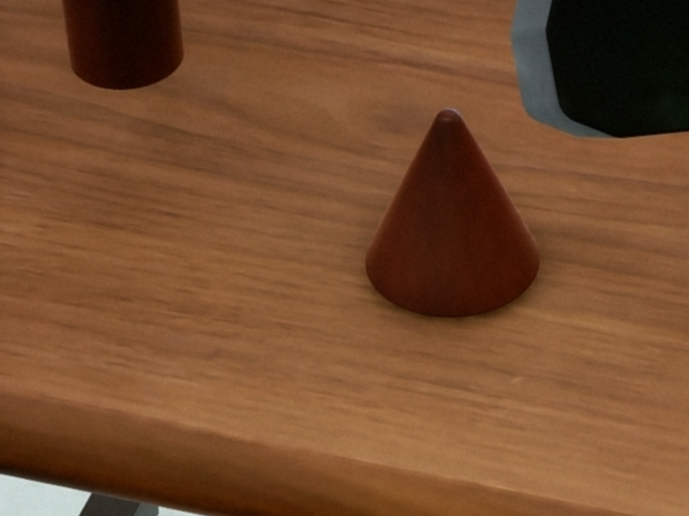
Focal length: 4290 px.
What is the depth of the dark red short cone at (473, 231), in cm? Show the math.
Actual size ≈ 3.8 cm
Edge pixels: (395, 192), (538, 265)
Size in the image = sqrt((538 - 395)^2 + (265 - 192)^2) = 161 px
Distance from the camera = focal length * actual size / size in the image = 4290 * 3.8 / 161 = 101.3 cm
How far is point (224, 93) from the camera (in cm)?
103.5
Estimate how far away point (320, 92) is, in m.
1.035
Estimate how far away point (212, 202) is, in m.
1.003
